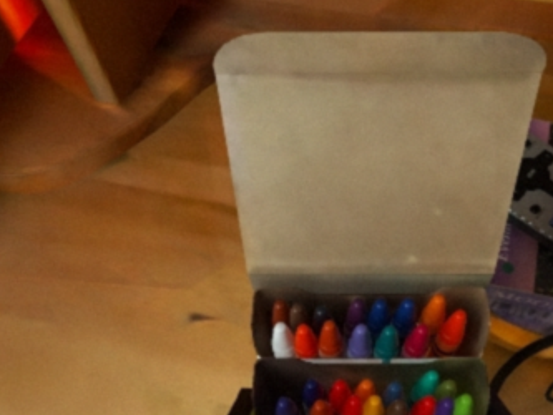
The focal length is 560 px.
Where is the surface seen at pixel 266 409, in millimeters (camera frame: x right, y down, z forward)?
(-4, 69, 186)

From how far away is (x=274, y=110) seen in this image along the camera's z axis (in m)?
0.14

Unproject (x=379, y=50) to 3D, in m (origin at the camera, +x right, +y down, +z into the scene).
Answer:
(0.022, -0.033, 0.118)

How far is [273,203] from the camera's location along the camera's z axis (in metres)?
0.15

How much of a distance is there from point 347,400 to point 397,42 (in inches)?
3.99

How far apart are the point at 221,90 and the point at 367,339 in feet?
0.27

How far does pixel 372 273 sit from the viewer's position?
16.2 cm

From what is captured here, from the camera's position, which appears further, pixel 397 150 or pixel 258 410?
pixel 258 410

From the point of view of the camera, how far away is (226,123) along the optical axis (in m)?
0.14

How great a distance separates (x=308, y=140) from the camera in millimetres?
139

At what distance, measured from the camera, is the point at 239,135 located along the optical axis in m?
0.14

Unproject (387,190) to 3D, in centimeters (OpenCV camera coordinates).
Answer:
(2.9, -0.5, 14.5)

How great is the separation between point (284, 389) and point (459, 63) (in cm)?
12.6

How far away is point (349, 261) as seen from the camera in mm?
160

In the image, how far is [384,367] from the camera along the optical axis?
0.17 meters

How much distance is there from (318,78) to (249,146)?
0.080 feet

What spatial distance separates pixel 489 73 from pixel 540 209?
16.4 cm

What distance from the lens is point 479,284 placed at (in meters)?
0.16

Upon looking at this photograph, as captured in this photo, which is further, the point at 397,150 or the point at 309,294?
the point at 309,294

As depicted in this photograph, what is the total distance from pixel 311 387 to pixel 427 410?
3.5cm

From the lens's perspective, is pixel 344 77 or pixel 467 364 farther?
pixel 467 364
